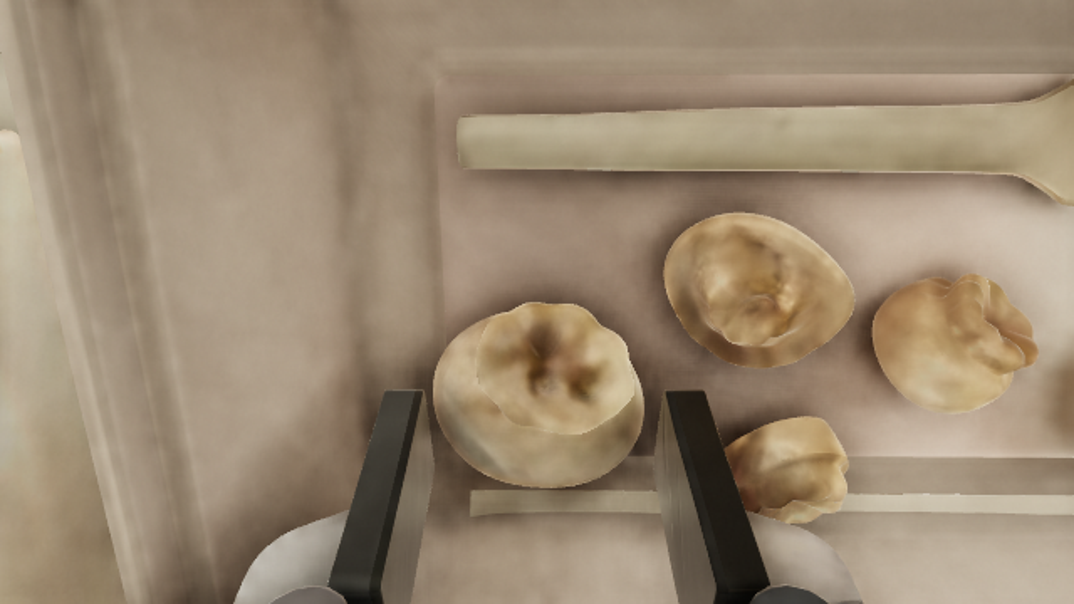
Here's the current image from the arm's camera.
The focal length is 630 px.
Width of the dumpling at column 771, row 302 please. (Unit: mm)
=> 31 mm
